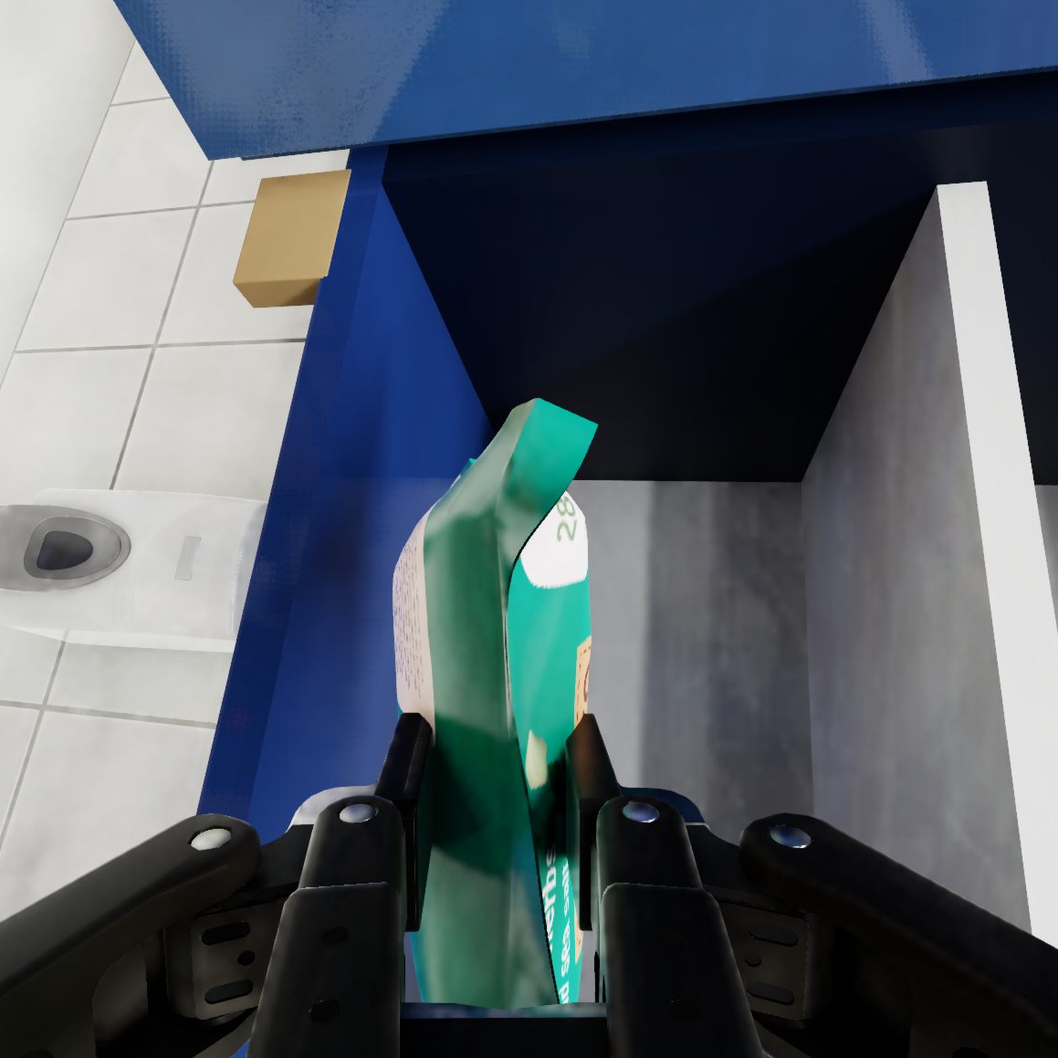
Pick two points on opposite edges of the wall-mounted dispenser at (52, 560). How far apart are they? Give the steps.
Actual size ≈ 7.9 cm
Edge pixels: (52, 592), (54, 505)
Apparent size = sqrt((54 - 52)^2 + (592 - 505)^2) = 87 px
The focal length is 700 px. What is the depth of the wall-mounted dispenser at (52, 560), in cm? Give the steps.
Depth = focal length * actual size / apparent size = 700 * 7.9 / 87 = 63.6 cm
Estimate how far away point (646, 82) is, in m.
0.260
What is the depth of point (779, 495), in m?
0.567
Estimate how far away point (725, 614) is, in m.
0.543
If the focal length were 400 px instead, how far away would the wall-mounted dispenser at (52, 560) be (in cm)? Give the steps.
Depth = focal length * actual size / apparent size = 400 * 7.9 / 87 = 36.3 cm
